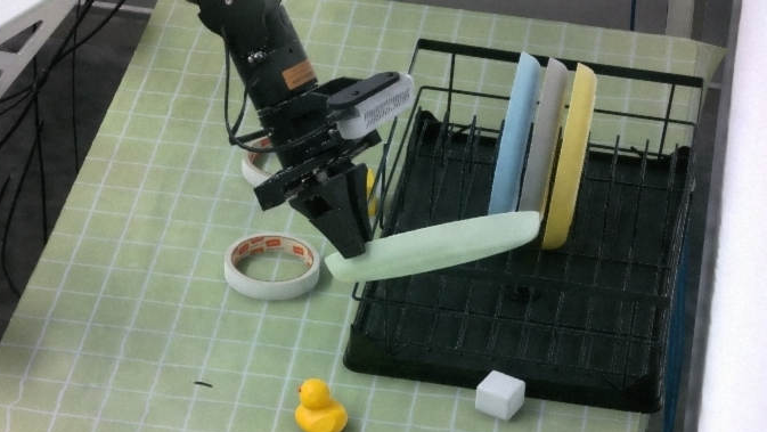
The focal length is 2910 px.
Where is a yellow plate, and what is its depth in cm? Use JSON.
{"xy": [565, 186], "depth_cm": 274.1}
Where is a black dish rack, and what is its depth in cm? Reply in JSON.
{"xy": [475, 272], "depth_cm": 261.8}
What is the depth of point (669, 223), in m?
2.903
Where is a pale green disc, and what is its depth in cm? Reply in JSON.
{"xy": [431, 249], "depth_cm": 235.9}
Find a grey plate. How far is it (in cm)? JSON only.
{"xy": [551, 113], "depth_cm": 274.6}
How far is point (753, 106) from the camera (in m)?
2.058
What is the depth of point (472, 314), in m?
2.760
